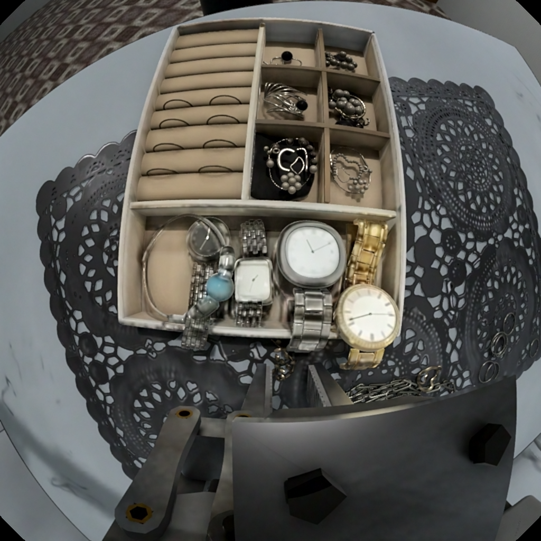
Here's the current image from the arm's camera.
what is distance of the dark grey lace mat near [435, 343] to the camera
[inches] 5.9
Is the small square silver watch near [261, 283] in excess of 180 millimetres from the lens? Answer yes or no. no
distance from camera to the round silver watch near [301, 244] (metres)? 0.129
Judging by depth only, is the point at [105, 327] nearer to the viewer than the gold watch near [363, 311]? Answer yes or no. no
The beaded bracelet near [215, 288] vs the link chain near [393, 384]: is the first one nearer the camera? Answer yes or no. yes
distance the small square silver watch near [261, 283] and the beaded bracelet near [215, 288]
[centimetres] 2.6
